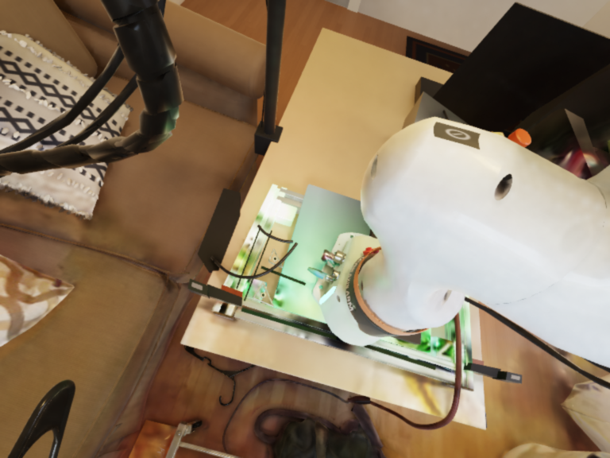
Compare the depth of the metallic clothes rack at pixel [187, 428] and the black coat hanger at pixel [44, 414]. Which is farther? the metallic clothes rack
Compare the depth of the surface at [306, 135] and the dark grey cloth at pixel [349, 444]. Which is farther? the dark grey cloth at pixel [349, 444]
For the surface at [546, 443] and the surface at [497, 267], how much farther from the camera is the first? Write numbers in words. one thousand twelve millimetres
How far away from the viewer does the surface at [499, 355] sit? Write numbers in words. one thousand three hundred six millimetres
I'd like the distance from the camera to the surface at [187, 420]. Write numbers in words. nine hundred seventy-four millimetres
